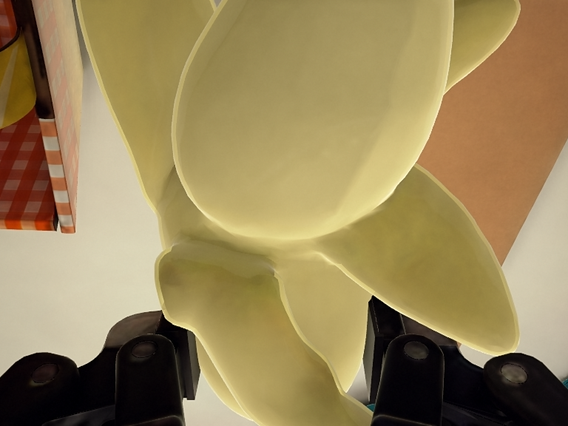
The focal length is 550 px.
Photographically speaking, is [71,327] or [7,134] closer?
[7,134]

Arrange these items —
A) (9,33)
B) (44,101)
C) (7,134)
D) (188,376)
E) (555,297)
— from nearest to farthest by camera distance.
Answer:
1. (188,376)
2. (44,101)
3. (7,134)
4. (9,33)
5. (555,297)

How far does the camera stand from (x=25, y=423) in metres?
0.100

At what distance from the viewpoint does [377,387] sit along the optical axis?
129 millimetres

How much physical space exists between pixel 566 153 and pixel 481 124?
0.213ft

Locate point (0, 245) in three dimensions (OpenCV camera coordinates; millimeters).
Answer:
(-171, 19, 336)

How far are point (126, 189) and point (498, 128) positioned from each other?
0.200m

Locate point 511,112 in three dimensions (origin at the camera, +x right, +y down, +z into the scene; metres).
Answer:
(0.109, -0.049, 0.266)

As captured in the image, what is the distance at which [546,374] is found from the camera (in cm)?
10.7

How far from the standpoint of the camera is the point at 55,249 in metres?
0.339

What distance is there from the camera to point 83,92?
0.277 metres

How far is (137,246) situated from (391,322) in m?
0.241

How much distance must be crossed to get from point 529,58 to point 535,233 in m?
0.124

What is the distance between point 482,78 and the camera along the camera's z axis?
10.05 inches

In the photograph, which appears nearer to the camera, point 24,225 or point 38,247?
point 24,225

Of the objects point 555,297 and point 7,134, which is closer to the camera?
point 7,134

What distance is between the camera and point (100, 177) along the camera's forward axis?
0.307m

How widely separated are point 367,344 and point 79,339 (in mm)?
308

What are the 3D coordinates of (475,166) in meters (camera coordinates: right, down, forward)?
(0.098, -0.024, 0.284)

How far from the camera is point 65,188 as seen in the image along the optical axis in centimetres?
19.4

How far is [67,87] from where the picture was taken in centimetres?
21.5

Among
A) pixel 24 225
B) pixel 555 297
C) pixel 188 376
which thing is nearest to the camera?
pixel 188 376

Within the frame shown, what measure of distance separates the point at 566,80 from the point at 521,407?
0.203 meters
